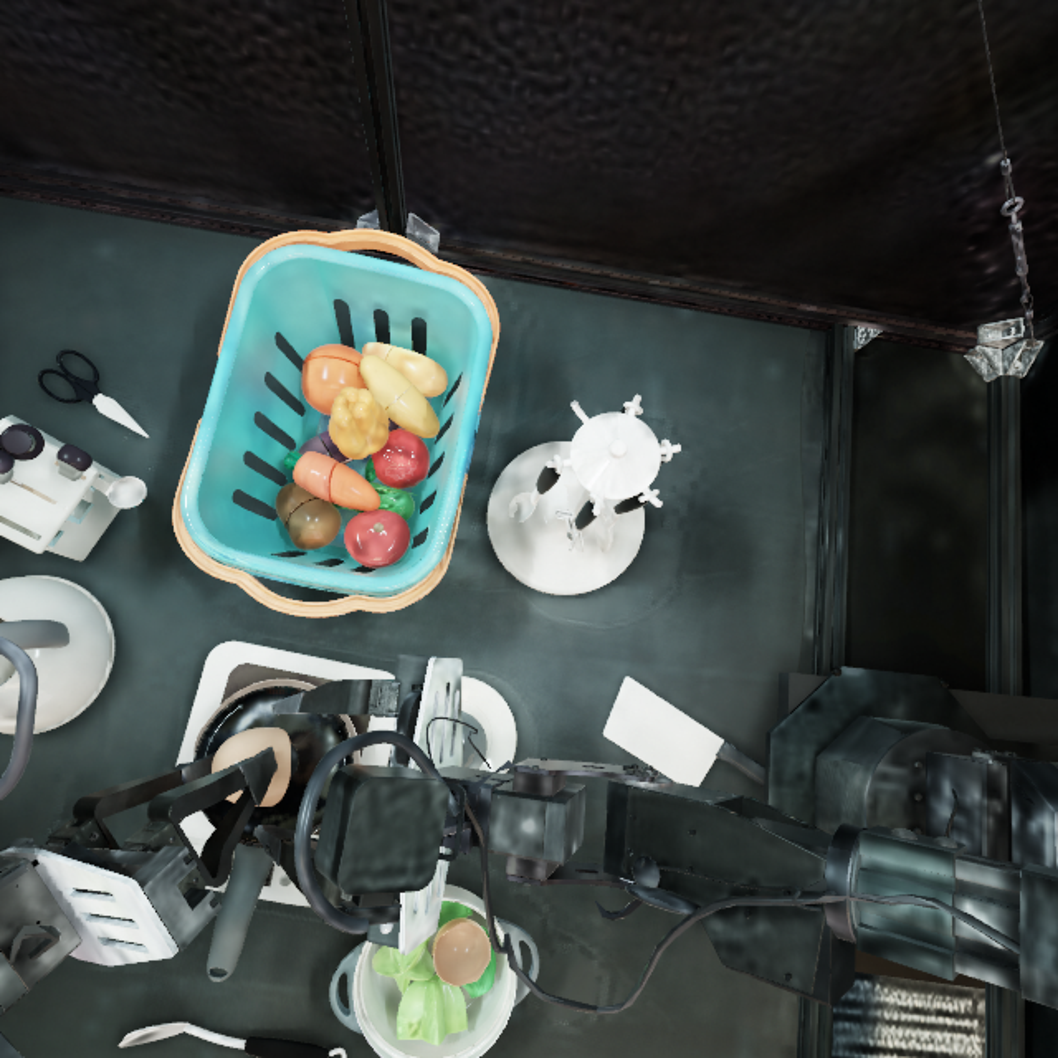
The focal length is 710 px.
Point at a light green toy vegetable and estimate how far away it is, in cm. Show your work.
Pixel: (438, 1004)
Opposite edges: (398, 1009), (465, 1009)
Apparent size = 465 − 398 = 67 px
True size ≈ 4.9 cm
Distance = focal length × true size ÷ apparent size = 710 × 4.9 ÷ 67 = 51.9 cm
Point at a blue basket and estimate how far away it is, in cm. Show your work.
Pixel: (296, 305)
Opposite edges: (288, 613), (394, 235)
Apparent size = √((394 − 288)² + (613 − 235)²) = 393 px
True size ≈ 28.5 cm
Distance = focal length × true size ÷ apparent size = 710 × 28.5 ÷ 393 = 51.5 cm
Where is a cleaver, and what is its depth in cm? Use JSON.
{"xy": [630, 724], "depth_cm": 60.6}
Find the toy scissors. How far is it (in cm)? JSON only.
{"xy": [109, 407], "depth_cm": 60.5}
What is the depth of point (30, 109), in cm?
55.5
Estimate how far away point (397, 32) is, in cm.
44.7
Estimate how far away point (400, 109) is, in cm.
51.1
